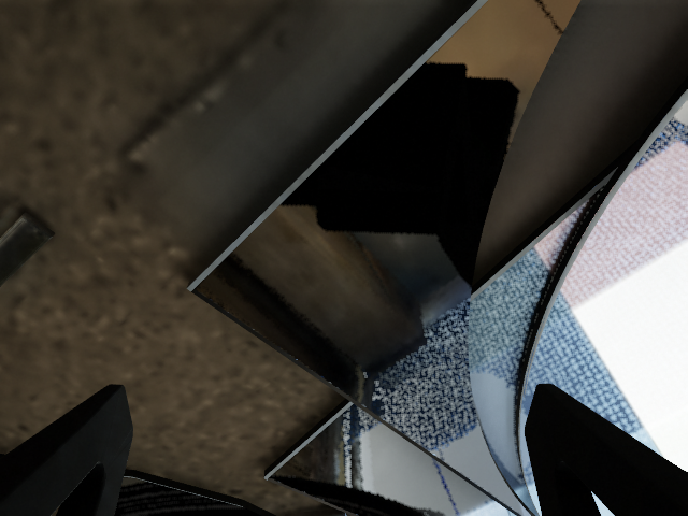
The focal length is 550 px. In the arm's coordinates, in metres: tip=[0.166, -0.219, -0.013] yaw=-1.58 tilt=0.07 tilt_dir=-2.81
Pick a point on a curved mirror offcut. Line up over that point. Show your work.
Curved mirror offcut: at (382, 259)
Spot straight below the gripper: (328, 326)
Error right in the picture ≈ 0.012 m
Error up in the picture ≈ 0.020 m
Picture right, in the arm's axes = (cos(yaw), sin(yaw)) = (cos(-1.58), sin(-1.58)) = (-0.009, -1.000)
Picture up, in the arm's axes = (-sin(yaw), cos(yaw)) = (1.000, -0.009)
Move = error right × picture right + error up × picture up = 0.012 × (-0.009, -1.000) + 0.020 × (1.000, -0.009) = (0.020, -0.012) m
Goal = tip + move = (0.166, -0.219) + (0.020, -0.012) = (0.186, -0.231) m
Distance to move = √(0.020² + (-0.012)²) = 0.023 m
Lined up before moving (within 0.02 m)? 0.023 ≥ 0.02, so no
